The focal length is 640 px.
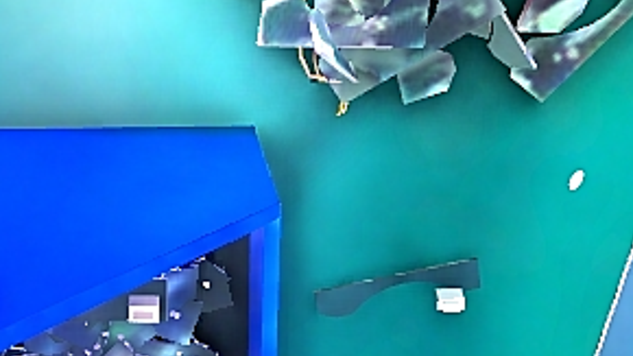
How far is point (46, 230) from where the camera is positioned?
105 millimetres

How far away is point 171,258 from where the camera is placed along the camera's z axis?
10.2 cm

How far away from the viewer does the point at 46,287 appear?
89mm

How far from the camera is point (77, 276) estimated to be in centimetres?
9.2

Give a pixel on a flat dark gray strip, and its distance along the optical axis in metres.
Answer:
(470,274), 0.197 metres

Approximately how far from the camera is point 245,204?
0.121 metres

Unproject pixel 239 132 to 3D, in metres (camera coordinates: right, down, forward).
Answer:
(-0.021, -0.012, 0.164)

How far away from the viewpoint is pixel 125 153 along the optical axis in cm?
14.4

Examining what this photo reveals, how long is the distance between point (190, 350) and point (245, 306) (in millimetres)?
17

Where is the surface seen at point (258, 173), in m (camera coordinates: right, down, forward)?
(-0.013, -0.001, 0.137)

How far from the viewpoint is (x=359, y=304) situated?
0.195 m

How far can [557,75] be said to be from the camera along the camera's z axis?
171 millimetres

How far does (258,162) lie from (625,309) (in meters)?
1.278

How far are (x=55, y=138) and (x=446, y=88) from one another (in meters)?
0.099
